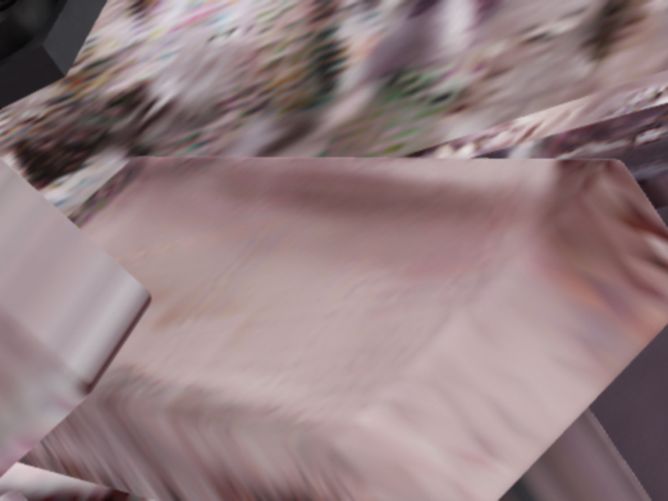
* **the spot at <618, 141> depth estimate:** 51.4 cm
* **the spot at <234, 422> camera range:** 38.4 cm
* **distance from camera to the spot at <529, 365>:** 37.2 cm
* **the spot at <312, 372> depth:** 38.1 cm
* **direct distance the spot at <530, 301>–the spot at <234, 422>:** 4.7 cm
